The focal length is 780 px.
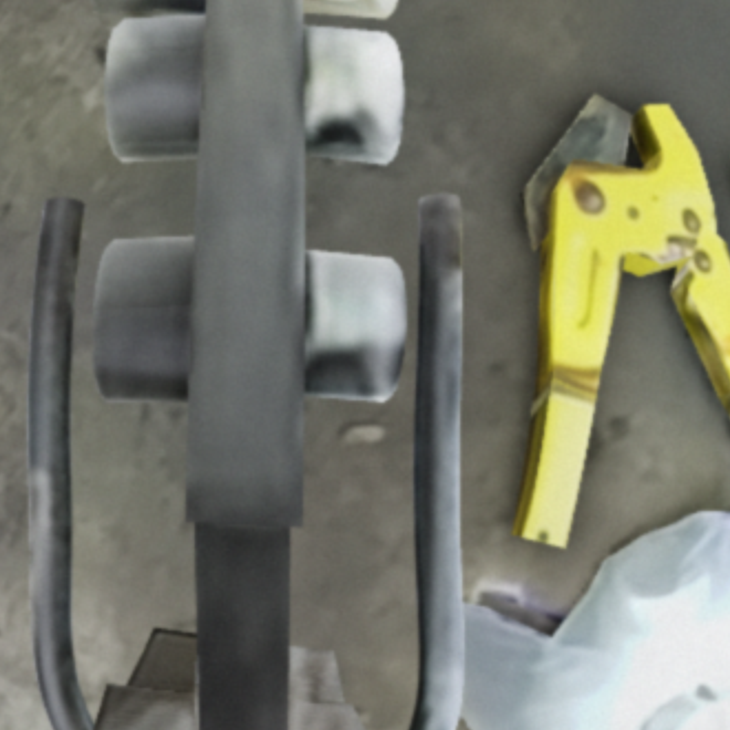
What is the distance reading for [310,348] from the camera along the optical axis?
0.108 meters

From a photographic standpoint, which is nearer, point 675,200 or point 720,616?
point 720,616

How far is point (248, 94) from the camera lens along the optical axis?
10.1 cm

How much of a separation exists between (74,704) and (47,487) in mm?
61

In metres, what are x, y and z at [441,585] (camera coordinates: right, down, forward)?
(0.020, 0.056, 0.196)

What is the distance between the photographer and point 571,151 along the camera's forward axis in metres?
0.345

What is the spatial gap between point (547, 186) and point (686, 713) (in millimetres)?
241

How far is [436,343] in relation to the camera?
0.204 m

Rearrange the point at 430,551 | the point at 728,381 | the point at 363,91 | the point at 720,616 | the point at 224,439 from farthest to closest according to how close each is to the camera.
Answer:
the point at 728,381 > the point at 720,616 > the point at 430,551 > the point at 363,91 > the point at 224,439

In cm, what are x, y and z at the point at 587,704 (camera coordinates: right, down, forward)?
(9.8, 14.2, 30.3)

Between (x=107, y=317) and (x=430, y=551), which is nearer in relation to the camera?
(x=107, y=317)

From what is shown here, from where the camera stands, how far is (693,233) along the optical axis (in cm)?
33.6

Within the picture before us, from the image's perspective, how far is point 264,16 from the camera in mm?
103

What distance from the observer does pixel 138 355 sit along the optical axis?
0.345 feet

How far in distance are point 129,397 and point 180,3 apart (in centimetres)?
7.2

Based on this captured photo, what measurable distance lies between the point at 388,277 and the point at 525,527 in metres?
0.227

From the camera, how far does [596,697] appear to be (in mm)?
303
